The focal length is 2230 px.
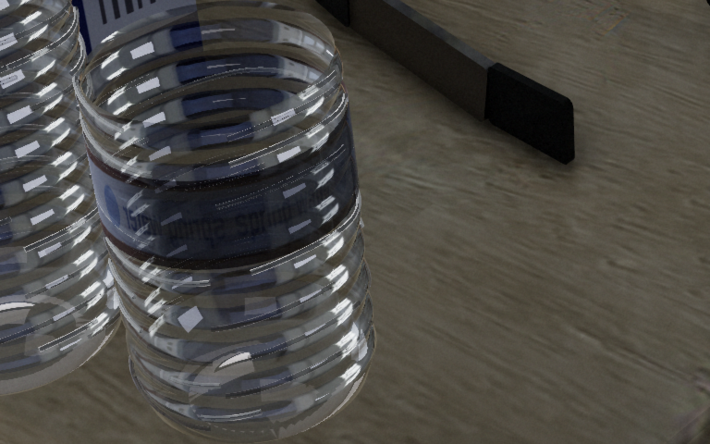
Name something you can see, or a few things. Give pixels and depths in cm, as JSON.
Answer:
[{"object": "small clear container", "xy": [227, 257], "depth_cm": 47.0}]

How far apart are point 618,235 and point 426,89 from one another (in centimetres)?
9.8

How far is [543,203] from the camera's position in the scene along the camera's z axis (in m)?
0.58

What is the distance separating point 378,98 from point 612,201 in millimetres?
90

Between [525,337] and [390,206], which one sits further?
[390,206]

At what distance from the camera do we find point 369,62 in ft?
2.16

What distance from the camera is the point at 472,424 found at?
50.7cm

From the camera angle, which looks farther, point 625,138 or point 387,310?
point 625,138

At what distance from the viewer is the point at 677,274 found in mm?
549

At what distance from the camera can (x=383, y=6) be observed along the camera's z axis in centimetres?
65.3

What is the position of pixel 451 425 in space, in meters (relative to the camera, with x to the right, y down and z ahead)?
(0.022, 0.046, 0.507)

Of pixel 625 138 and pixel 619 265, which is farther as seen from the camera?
pixel 625 138

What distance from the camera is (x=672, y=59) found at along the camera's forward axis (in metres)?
0.64

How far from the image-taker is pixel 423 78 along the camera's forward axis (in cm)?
64.3

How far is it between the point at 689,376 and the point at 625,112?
0.407ft

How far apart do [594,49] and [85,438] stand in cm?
21.3

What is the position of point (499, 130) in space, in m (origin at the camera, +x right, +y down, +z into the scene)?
(0.040, -0.025, 0.617)

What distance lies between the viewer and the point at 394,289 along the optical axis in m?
0.56
